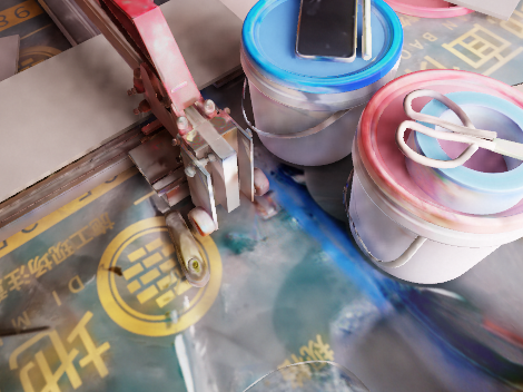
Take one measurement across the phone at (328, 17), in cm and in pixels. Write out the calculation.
Actual span: about 7.7 cm
Edge pixels: (298, 16), (357, 19)
Span in pixels = sqrt((357 - 298)^2 + (19 - 16)^2) = 59 px
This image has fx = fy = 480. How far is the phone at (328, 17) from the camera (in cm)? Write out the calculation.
Depth = focal length * actual span / span in pixels = 480 * 7.7 / 59 = 62.6 cm
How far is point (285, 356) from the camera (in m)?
0.583
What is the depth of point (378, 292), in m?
0.624
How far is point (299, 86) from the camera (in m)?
0.585
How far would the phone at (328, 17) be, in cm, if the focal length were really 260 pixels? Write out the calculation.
Depth = focal length * actual span / span in pixels = 260 * 7.7 / 59 = 33.9 cm
